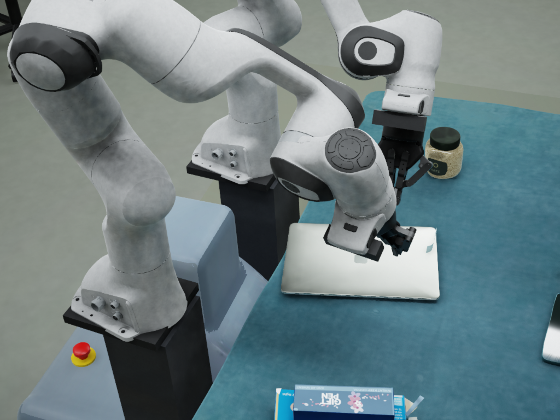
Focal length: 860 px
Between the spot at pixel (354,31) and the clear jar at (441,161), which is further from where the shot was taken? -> clear jar at (441,161)
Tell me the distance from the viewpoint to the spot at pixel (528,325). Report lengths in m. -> 1.60
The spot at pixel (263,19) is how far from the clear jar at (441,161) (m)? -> 0.50
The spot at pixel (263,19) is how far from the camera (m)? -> 1.75
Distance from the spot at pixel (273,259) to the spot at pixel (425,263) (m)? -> 0.48
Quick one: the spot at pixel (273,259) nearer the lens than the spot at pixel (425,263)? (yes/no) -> no
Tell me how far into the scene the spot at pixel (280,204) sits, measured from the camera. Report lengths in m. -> 2.01
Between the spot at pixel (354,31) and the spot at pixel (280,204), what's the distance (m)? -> 0.60
